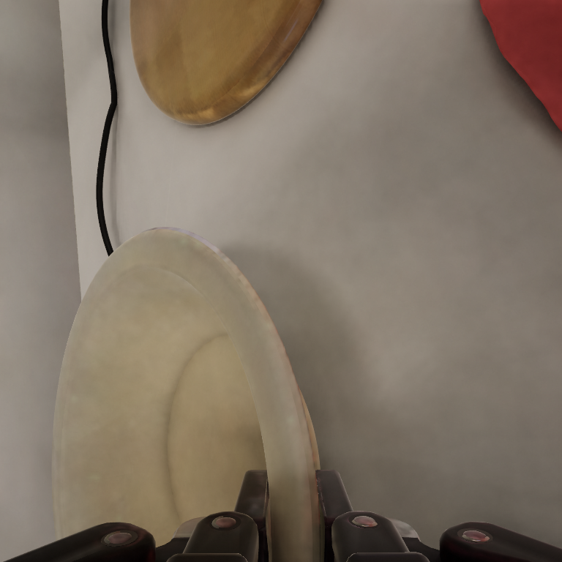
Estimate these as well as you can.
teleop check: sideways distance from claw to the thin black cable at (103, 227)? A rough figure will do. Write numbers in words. left eleven centimetres
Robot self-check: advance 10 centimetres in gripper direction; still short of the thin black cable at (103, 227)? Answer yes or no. yes
